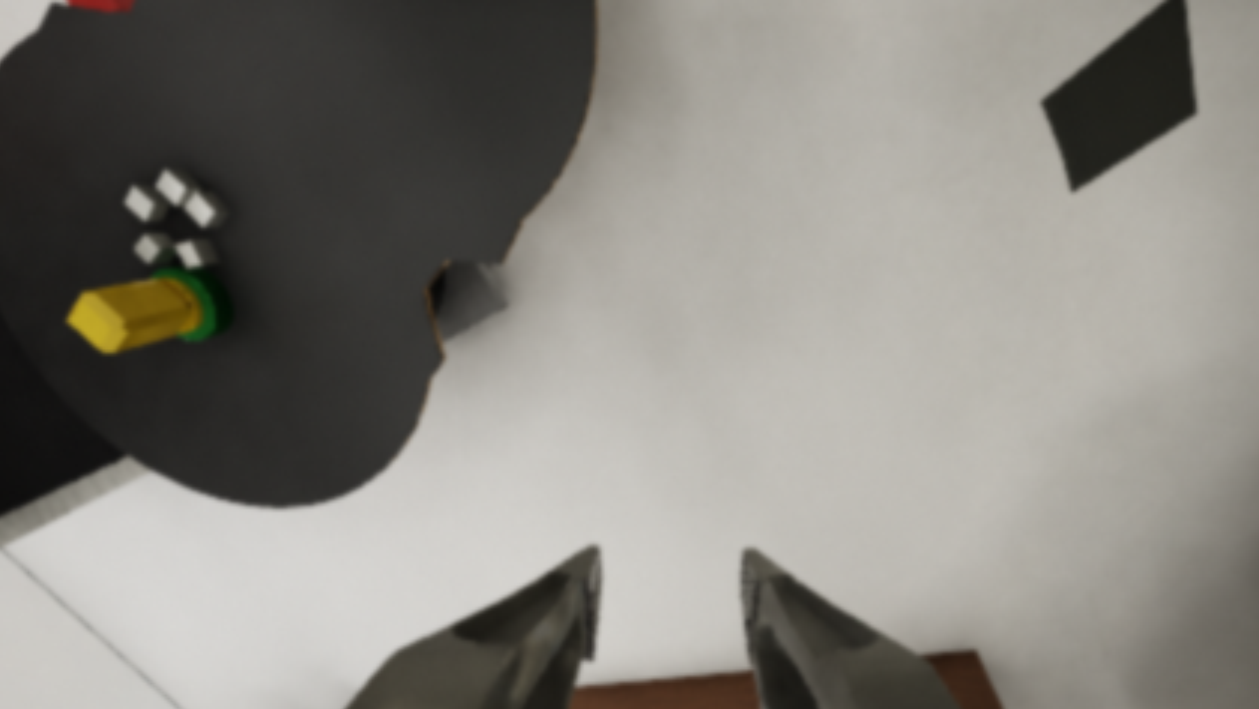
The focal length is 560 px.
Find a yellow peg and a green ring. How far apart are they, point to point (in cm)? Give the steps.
Yellow peg: pixel (168, 312), depth ~ 17.5 cm
Green ring: pixel (210, 288), depth ~ 18.6 cm
Gap across the image ~ 1.1 cm
Depth gap = 18.6 - 17.5 = 1.1 cm
Straight-line distance = sqrt(gap across the image**2 + depth gap**2) = sqrt(1.1**2 + 1.1**2) = 1.6 cm
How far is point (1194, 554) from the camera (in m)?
0.289
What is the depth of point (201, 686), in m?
0.457
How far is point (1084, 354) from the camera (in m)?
0.256
